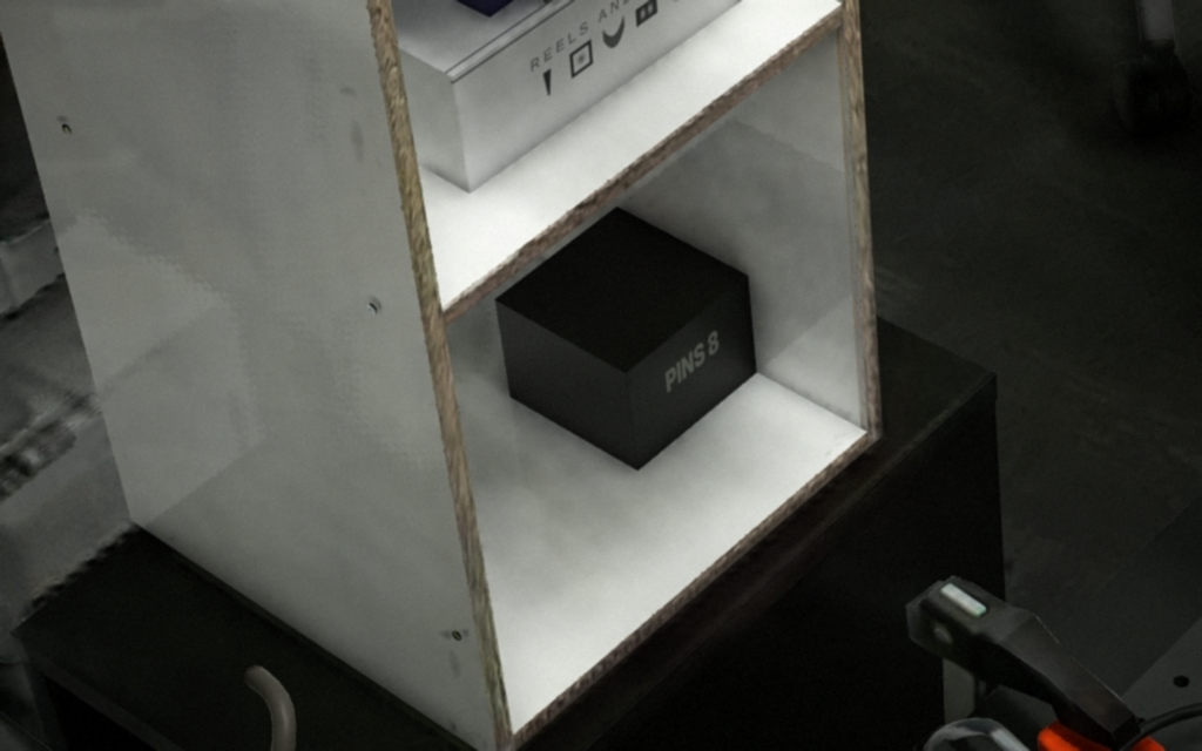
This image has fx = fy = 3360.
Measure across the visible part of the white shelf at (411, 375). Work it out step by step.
Actual span ~ 43.1 cm
Edge pixels: (93, 375), (879, 375)
Span in the image = 879 - 93 = 786 px
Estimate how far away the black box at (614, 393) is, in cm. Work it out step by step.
Actual span ~ 13.1 cm
Edge pixels: (519, 402), (746, 381)
Span in the image = sqrt((746 - 519)**2 + (402 - 381)**2) = 228 px
Depth = focal length * actual span / span in the image = 3360 * 13.1 / 228 = 193.1 cm
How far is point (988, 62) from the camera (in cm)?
292.6
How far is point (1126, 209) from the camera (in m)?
2.77
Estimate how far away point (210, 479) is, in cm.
179.9
